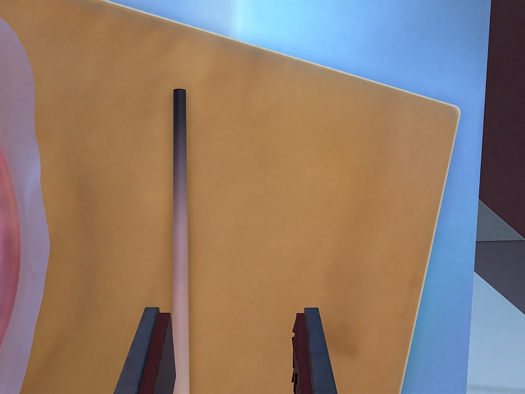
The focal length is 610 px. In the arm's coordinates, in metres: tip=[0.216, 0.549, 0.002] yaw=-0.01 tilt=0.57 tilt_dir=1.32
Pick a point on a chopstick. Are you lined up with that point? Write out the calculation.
Chopstick: pixel (180, 216)
Where the gripper would land: (213, 315)
Offset right in the picture ≈ -0.013 m
Offset up in the picture ≈ 0.036 m
Picture right, in the arm's axes = (cos(yaw), sin(yaw)) = (cos(-0.01), sin(-0.01)) = (1.000, -0.010)
Picture up, in the arm's axes = (-sin(yaw), cos(yaw)) = (0.010, 1.000)
Move = offset right × picture right + offset up × picture up = -0.013 × (1.000, -0.010) + 0.036 × (0.010, 1.000) = (-0.013, 0.036) m
Target = tip + move = (0.216, 0.549) + (-0.013, 0.036) = (0.203, 0.585) m
Length of the move = √((-0.013)² + 0.036²) = 0.038 m
Lined up (within 0.02 m)? 0.038 ≥ 0.02, so no
